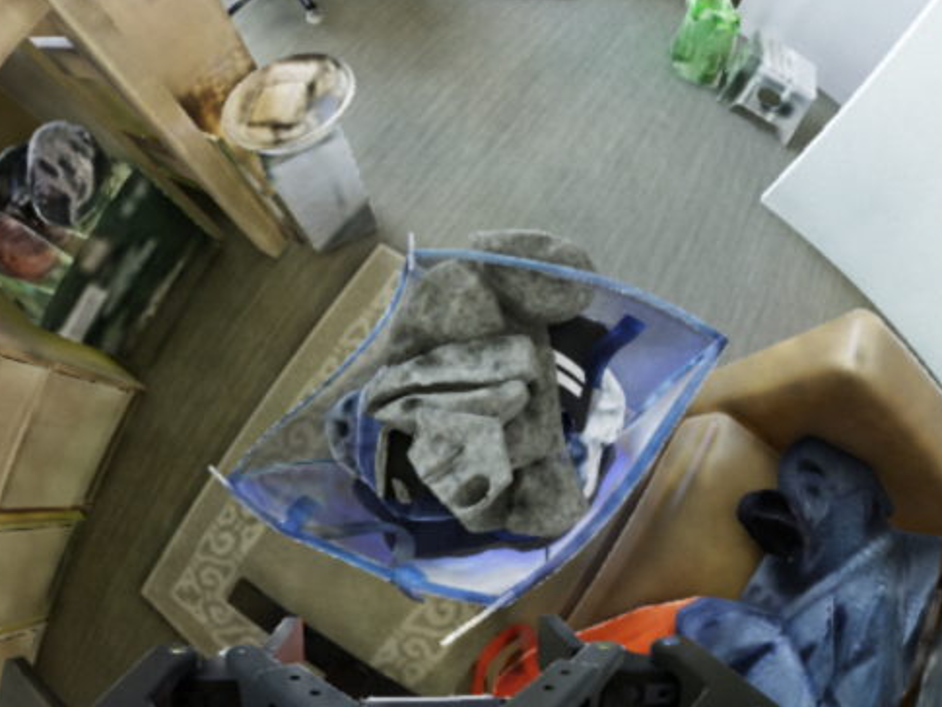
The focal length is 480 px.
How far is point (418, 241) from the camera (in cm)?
107.2
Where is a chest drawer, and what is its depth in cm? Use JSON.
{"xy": [67, 445], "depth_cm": 91.4}
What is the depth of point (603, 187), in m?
1.036
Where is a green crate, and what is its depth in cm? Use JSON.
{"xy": [148, 257], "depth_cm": 92.9}
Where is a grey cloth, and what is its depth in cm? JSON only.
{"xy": [436, 399], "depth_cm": 42.9}
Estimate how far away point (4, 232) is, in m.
0.645
